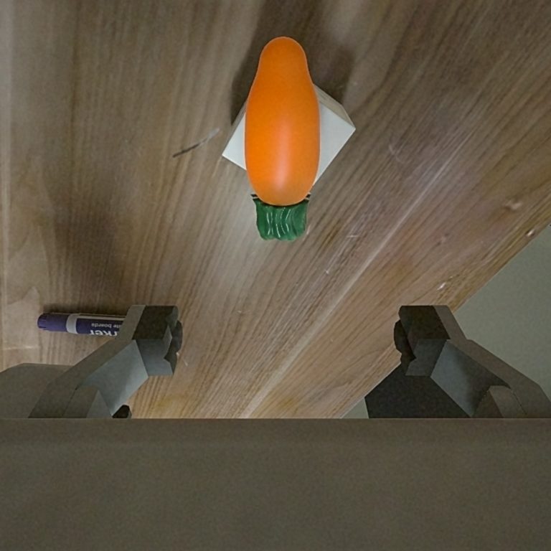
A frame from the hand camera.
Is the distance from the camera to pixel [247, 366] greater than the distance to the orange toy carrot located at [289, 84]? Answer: yes
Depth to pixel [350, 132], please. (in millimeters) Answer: 192 millimeters
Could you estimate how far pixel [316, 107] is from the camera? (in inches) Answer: 6.3 inches
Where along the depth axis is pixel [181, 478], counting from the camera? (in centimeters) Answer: 6.7 centimeters
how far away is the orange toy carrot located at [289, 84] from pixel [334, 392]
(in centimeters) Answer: 35.6 centimeters
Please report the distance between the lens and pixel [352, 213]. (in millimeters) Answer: 279 millimeters
